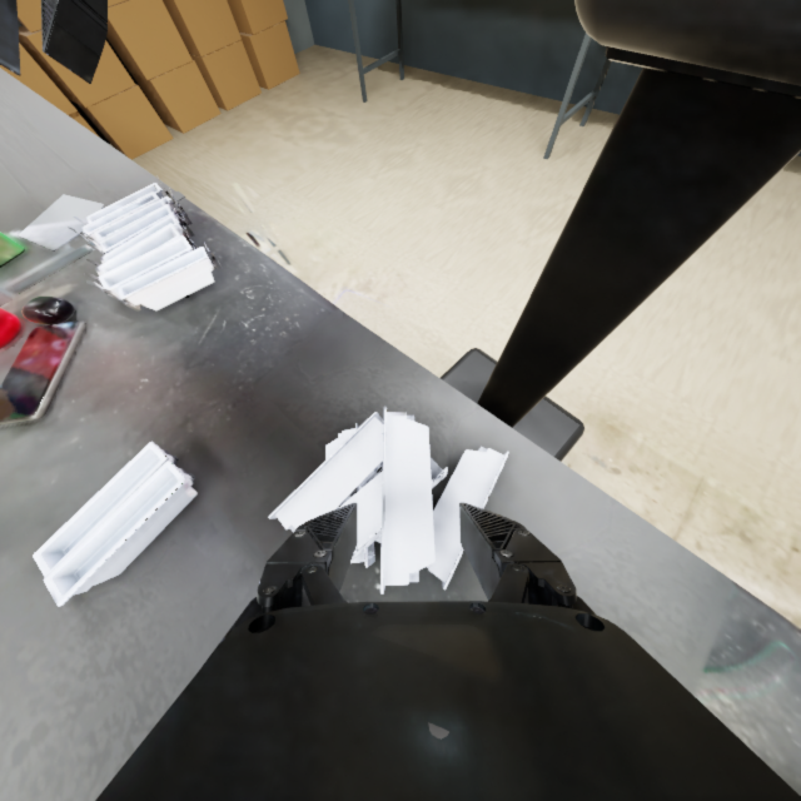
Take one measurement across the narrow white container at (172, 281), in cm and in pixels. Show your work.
Physical span ≈ 15.5 cm
Edge pixels: (122, 303), (218, 261)
Apparent span = √((218 - 122)² + (303 - 261)²) = 105 px
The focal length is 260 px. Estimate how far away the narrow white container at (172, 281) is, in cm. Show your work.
Distance = focal length · physical span / apparent span = 260 · 15.5 / 105 = 38.4 cm
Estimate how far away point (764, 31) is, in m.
0.112
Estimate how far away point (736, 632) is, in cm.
21.7
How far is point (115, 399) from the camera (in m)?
0.360
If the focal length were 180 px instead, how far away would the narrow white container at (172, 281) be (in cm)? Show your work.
Distance = focal length · physical span / apparent span = 180 · 15.5 / 105 = 26.6 cm
